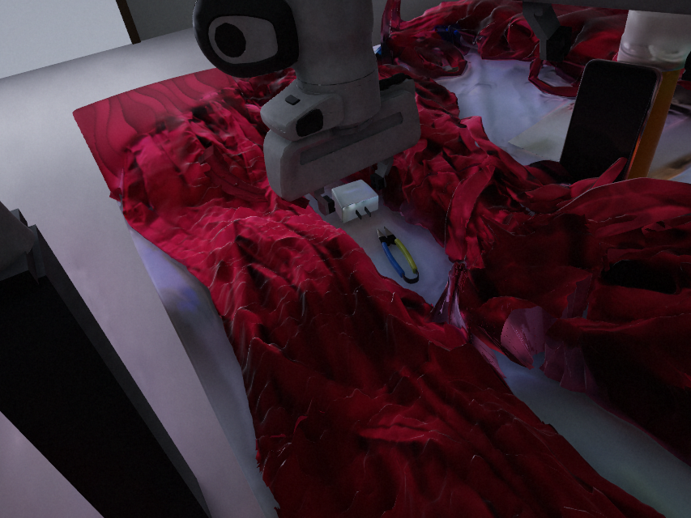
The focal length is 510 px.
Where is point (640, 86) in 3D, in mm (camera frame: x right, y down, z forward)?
(310, -182, 527)

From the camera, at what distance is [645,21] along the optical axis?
1.669 feet

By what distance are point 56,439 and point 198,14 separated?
65.2 centimetres

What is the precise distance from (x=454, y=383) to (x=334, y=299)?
126mm

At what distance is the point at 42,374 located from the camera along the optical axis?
70.8cm

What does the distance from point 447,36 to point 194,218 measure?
696mm

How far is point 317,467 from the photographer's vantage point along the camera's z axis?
1.277 feet

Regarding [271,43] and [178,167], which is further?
[178,167]

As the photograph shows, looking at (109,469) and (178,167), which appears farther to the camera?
(109,469)

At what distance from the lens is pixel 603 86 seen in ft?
1.814

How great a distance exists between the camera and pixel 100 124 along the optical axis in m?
0.850

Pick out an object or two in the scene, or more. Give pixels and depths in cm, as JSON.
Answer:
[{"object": "red fabric strip", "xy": [254, 192], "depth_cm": 64.4}, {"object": "white charger plug", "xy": [361, 195], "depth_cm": 64.4}]

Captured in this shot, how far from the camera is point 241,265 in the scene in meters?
0.544

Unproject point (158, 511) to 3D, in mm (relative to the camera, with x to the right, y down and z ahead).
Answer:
(-359, 485, 985)

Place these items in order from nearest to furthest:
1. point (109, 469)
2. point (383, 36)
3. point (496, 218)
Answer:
point (496, 218), point (109, 469), point (383, 36)

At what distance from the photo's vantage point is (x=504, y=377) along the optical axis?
439mm

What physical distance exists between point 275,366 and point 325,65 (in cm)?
29.4

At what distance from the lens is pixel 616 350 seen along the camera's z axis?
386 mm
